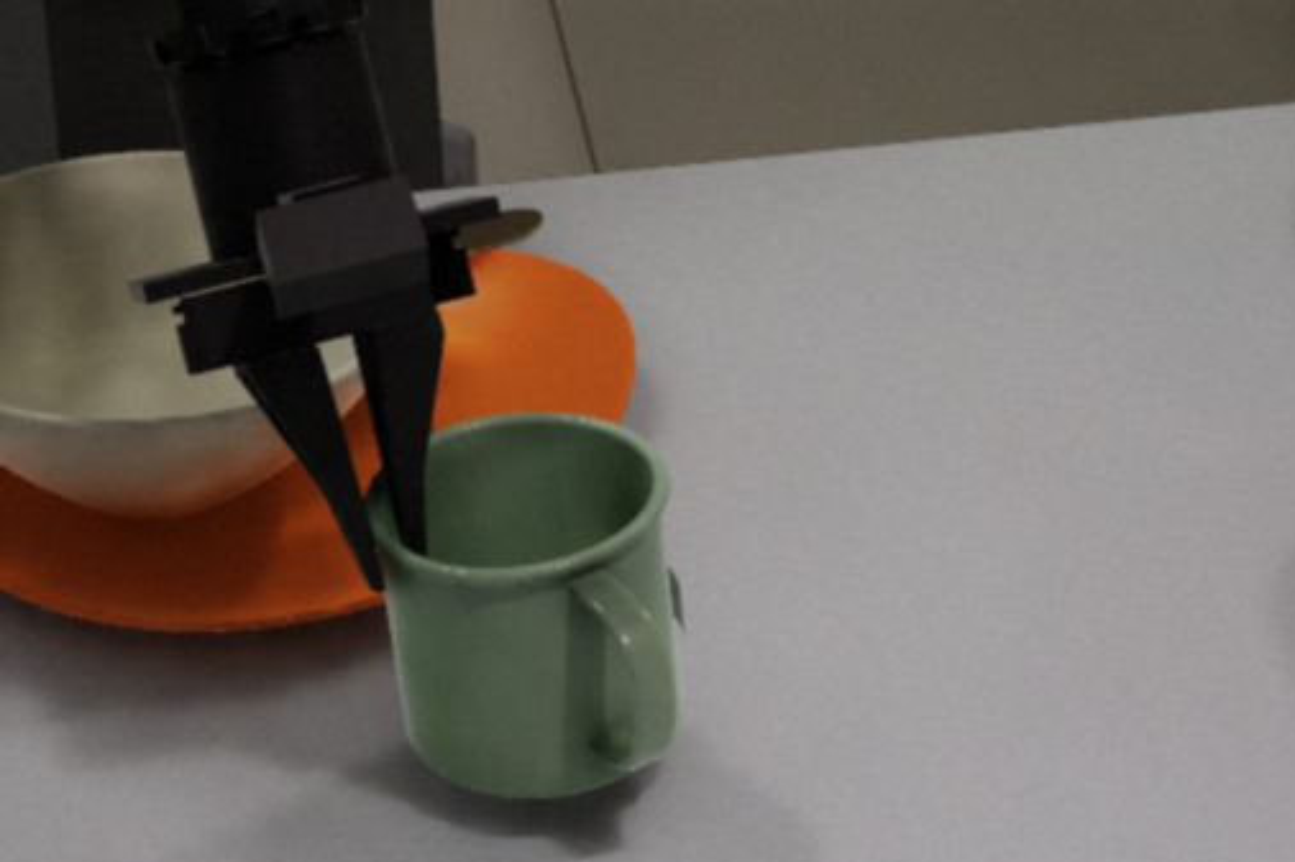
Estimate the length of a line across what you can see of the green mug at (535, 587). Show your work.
Physical span ≈ 11.4 cm
Edge pixels: (503, 414), (573, 792)
Span in the image = √((573 - 503)² + (792 - 414)²) = 384 px
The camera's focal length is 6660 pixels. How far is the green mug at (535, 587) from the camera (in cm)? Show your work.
Distance = focal length · physical span / span in the image = 6660 · 11.4 / 384 = 197.7 cm
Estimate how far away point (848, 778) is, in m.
1.950
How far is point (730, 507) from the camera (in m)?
2.070
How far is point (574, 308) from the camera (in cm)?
213.9
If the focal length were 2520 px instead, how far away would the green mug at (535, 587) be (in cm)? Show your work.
Distance = focal length · physical span / span in the image = 2520 · 11.4 / 384 = 74.8 cm
